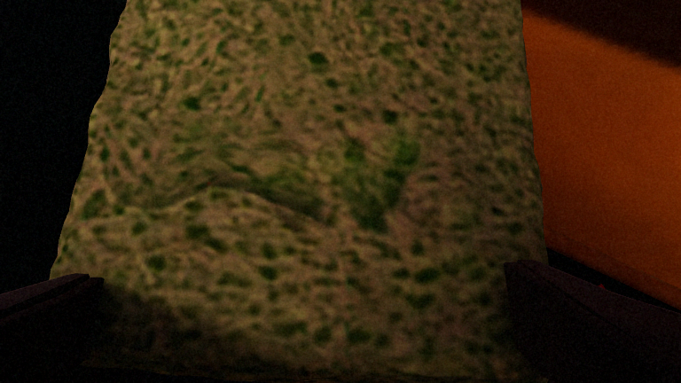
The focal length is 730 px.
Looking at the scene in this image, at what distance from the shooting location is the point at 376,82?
118 mm

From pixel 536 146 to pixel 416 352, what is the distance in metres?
0.228

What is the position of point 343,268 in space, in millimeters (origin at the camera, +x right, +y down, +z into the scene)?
(0, 11, 102)

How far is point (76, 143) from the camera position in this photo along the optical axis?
0.324 m

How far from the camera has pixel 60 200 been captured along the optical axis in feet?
1.003

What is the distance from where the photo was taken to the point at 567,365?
72 millimetres

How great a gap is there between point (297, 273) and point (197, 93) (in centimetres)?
3.6

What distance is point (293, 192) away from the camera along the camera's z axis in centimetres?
10.8

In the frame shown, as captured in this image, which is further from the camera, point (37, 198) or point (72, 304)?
point (37, 198)

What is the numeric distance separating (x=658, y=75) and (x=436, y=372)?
0.283 metres

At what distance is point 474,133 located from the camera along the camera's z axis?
113 millimetres

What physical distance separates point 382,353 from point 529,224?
2.9 cm

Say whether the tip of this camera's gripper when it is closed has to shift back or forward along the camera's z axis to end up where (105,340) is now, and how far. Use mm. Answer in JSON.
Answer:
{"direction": "back", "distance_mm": 19}

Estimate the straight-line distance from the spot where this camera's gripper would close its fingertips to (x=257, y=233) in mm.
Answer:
16

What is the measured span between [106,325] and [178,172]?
25mm

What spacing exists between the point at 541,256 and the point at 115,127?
0.218ft

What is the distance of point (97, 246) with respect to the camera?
103mm

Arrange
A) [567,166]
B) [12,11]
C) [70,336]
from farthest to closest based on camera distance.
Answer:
[12,11] > [567,166] > [70,336]

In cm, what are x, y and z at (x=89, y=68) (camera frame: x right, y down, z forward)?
(-12.0, -5.9, 35.1)

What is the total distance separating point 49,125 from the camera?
1.081 ft

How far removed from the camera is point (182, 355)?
95 mm

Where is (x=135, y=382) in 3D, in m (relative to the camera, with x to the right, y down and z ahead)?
(-0.073, 0.068, 0.260)

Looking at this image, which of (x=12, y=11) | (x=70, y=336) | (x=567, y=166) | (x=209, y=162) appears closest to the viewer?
(x=70, y=336)

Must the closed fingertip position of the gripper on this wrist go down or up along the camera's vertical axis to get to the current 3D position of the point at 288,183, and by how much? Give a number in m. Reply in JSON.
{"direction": "up", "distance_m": 0.018}

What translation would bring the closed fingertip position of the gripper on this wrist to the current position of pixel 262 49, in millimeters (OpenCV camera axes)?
(-7, -41, 7)
